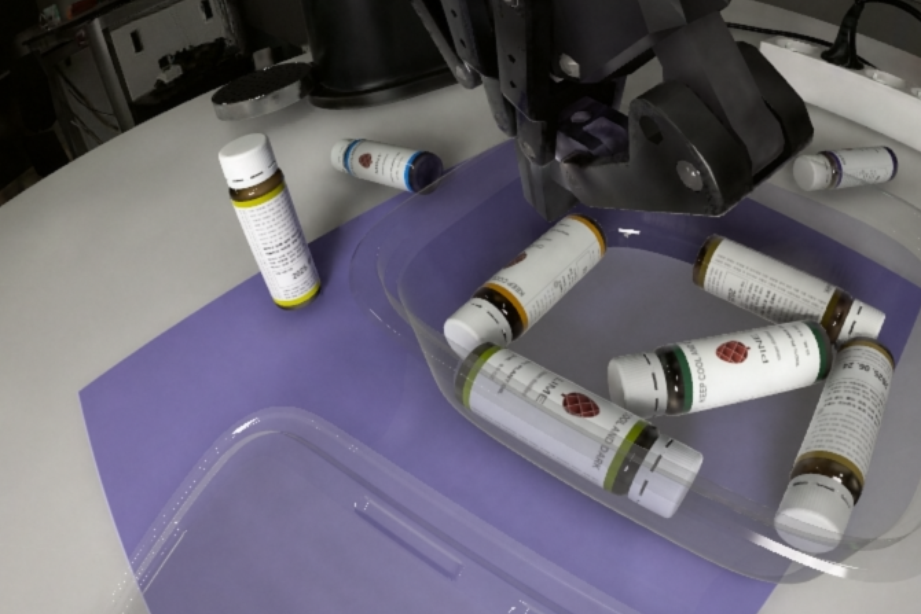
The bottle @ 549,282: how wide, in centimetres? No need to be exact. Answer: 2 cm.
